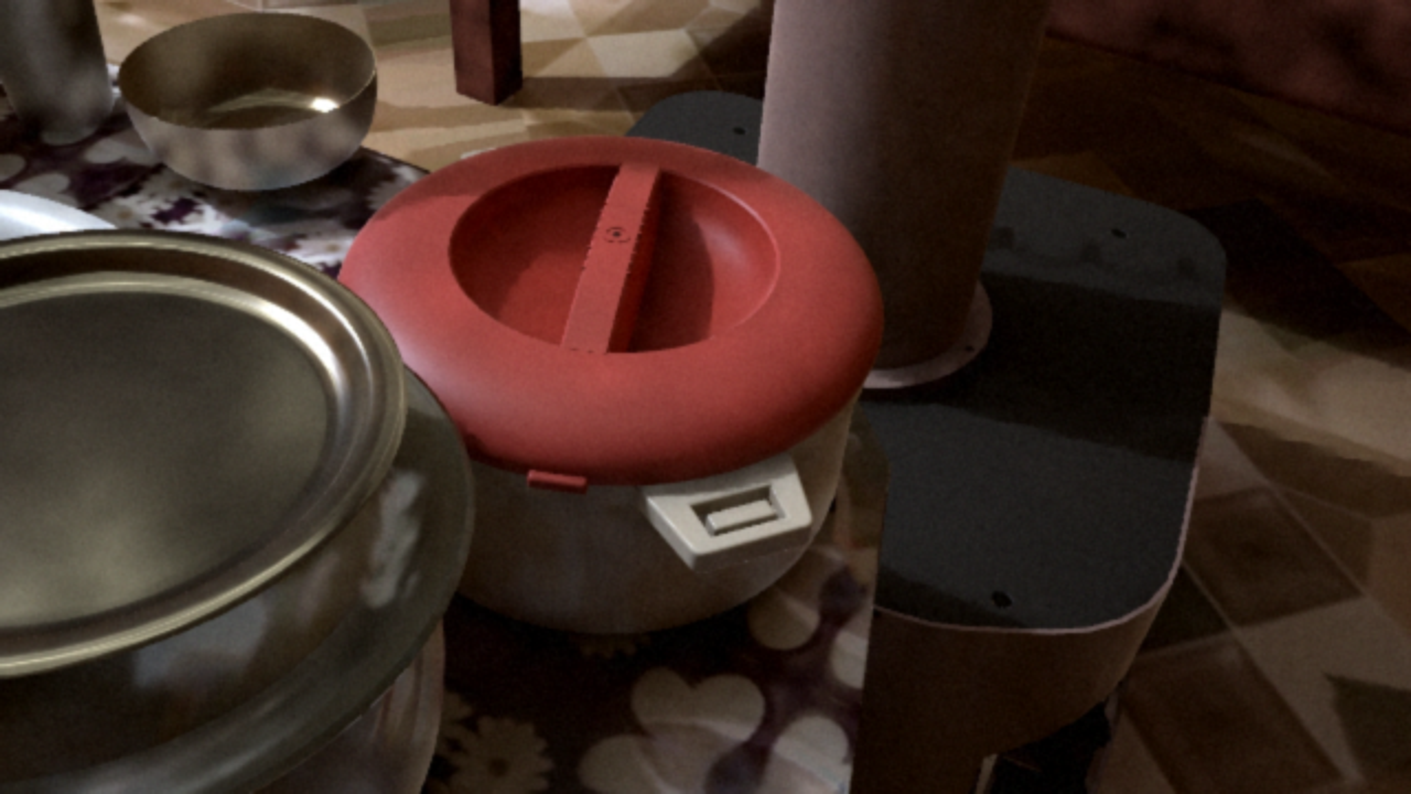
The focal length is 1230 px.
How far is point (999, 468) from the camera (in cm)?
75.9
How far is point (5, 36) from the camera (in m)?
0.60
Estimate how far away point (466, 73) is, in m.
1.50
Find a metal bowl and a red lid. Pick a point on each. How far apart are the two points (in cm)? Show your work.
Metal bowl: at (239, 111), depth ≈ 66.5 cm
Red lid: at (744, 296), depth ≈ 43.3 cm
Offset in the image plane ≈ 29.2 cm
Depth offset = 66.5 - 43.3 = 23.2 cm
Straight-line distance = √(offset in the image plane² + depth offset²) = √(29.2² + 23.2²) = 37.3 cm
